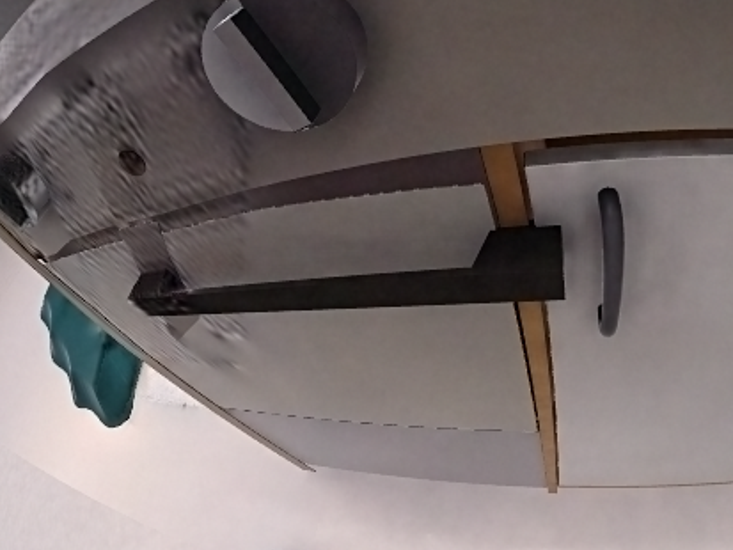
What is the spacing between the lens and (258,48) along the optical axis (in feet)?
0.313

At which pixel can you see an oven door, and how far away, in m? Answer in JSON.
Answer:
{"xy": [355, 282], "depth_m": 0.161}

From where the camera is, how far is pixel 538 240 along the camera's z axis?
0.141 m

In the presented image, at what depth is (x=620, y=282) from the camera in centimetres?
12.7

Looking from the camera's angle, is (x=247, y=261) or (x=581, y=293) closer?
(x=581, y=293)

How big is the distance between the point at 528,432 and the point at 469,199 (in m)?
0.210

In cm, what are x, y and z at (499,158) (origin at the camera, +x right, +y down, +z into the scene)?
(3.9, -3.5, 12.9)

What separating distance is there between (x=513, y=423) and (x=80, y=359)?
2.502 ft

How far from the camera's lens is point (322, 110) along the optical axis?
0.114 meters

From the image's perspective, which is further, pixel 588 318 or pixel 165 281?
pixel 165 281

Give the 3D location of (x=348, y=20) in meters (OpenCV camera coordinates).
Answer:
(-0.004, -0.061, 0.097)

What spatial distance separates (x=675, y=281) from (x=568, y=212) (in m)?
0.056

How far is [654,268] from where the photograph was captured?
143 mm

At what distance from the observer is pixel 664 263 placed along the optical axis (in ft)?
0.458

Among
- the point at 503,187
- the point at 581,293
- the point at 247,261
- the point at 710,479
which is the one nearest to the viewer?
the point at 503,187

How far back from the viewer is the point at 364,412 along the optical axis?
32.1 cm

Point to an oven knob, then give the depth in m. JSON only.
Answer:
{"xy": [25, 208], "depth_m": 0.184}

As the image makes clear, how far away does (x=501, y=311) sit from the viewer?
18.6 cm

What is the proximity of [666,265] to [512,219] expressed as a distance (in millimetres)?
61
